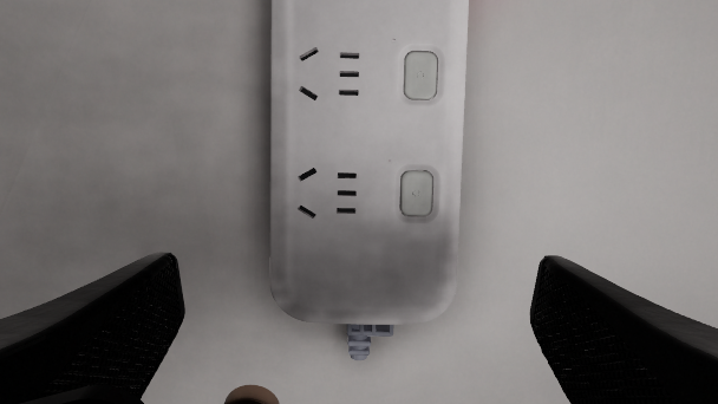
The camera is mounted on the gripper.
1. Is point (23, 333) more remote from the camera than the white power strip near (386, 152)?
no
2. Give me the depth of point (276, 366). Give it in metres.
0.197
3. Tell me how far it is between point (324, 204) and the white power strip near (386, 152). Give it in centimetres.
2.9
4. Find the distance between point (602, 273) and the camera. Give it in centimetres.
19.4
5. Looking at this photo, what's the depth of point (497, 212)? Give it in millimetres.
191
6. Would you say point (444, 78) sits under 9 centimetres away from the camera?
no
